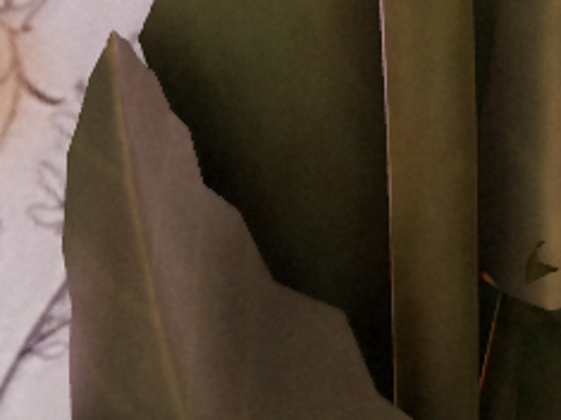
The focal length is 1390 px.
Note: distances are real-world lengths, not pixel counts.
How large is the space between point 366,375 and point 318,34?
0.069ft

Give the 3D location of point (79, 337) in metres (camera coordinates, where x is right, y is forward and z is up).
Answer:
(-0.012, 0.085, -0.008)

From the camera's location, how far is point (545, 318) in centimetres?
7.0

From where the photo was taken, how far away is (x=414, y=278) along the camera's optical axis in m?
0.07

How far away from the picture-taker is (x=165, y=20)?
84 mm

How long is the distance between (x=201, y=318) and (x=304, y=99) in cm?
1.4

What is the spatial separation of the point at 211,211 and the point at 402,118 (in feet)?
0.04

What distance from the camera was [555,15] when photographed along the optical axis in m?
0.07

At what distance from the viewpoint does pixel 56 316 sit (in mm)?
177

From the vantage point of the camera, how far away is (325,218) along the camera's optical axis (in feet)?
0.26

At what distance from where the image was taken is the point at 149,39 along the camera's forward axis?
0.280ft

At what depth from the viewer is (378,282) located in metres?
0.08

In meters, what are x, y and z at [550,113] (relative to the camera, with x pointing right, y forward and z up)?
(0.013, 0.068, 0.005)

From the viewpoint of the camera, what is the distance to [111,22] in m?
0.17

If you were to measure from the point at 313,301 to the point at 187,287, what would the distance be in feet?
0.03

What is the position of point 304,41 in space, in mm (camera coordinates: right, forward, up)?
(1, 77, 9)

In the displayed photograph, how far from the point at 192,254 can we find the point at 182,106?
1.5 cm
